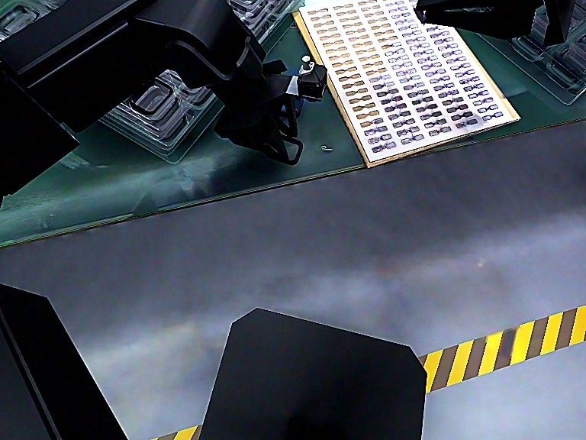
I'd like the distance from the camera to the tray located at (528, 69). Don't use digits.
Five hundred thirty-six millimetres
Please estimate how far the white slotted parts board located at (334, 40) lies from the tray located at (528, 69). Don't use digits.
Three hundred thirty-one millimetres
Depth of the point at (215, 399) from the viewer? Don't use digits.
Eight hundred ninety-nine millimetres
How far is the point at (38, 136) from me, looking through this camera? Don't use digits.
Two hundred seventy-two millimetres
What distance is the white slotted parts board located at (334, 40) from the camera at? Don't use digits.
Five hundred twenty-nine millimetres
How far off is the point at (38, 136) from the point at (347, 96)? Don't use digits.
Three hundred ninety-five millimetres
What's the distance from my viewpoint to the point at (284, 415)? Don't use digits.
Eight hundred ninety-six millimetres
